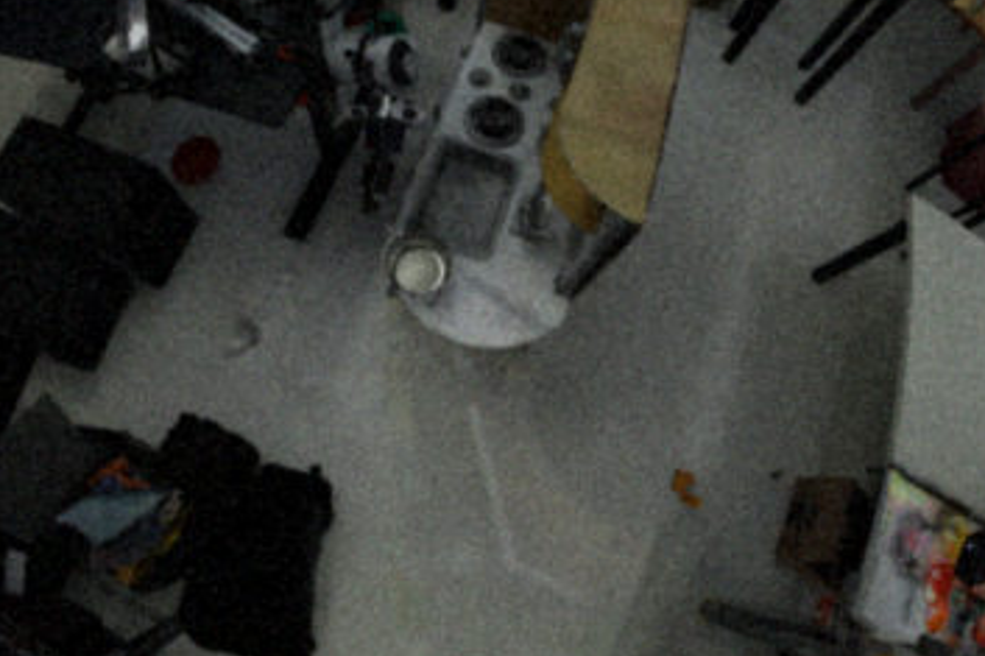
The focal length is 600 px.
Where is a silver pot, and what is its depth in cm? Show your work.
Pixel: (419, 272)
Endpoints: (399, 292), (437, 235)
Size in the image = √((437 − 399)² + (292 − 235)²) = 69 px
True size ≈ 13.5 cm
Distance = focal length × true size / size in the image = 600 × 13.5 / 69 = 117.4 cm
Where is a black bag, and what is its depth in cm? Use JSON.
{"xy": [199, 450], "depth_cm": 128.8}
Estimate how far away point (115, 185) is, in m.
1.413
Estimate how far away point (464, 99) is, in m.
1.269
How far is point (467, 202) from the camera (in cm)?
128.7
